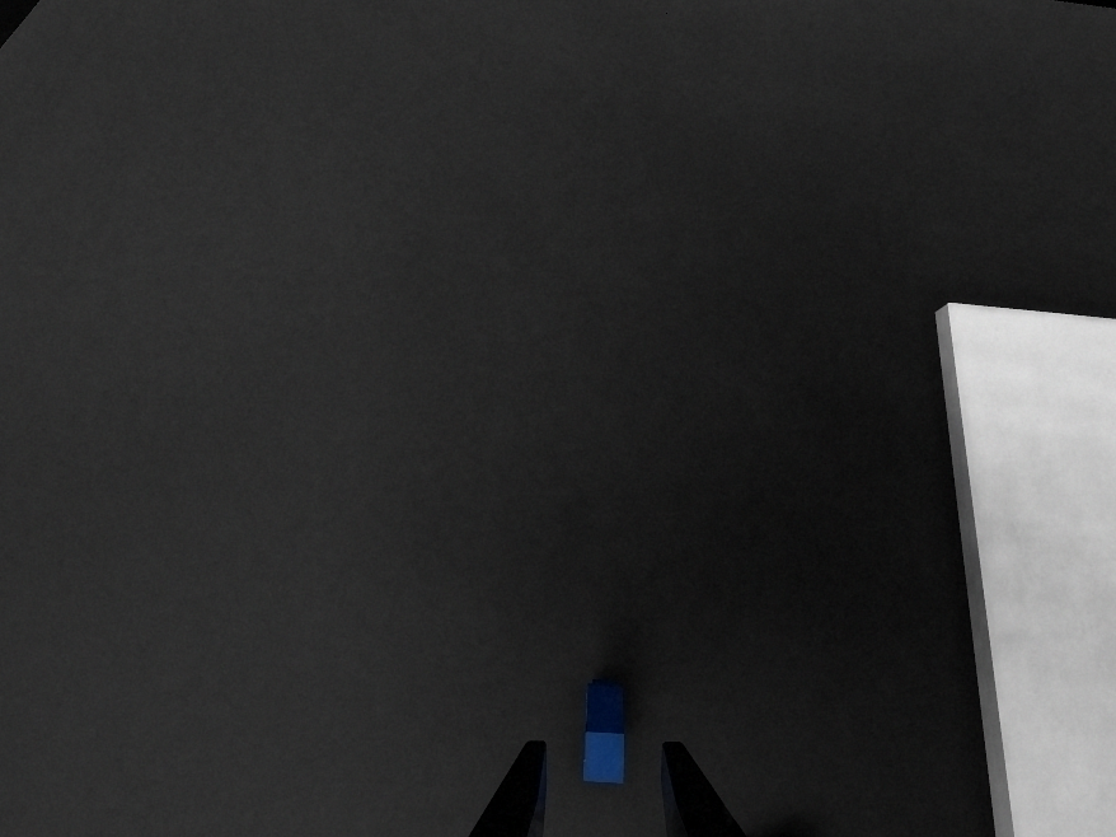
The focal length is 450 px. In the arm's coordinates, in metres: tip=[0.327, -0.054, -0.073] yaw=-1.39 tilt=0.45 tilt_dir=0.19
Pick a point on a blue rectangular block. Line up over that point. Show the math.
Blue rectangular block: pixel (606, 752)
Spot straight below the gripper: (603, 741)
Error right in the image ≈ 0.002 m
Error up in the image ≈ -0.002 m
Image right, in the arm's axes = (cos(yaw), sin(yaw)) = (cos(-1.39), sin(-1.39)) = (0.180, -0.984)
Image up, in the arm's axes = (-sin(yaw), cos(yaw)) = (0.984, 0.180)
Move = error right × image right + error up × image up = 0.002 × (0.180, -0.984) + (-0.002) × (0.984, 0.180) = (-0.002, -0.002) m
Goal = tip + move = (0.327, -0.054) + (-0.002, -0.002) = (0.325, -0.056) m
Distance to move = √((-0.002)² + (-0.002)²) = 0.003 m
Lined up before moving (within 0.02 m)? 0.003 < 0.02, so yes
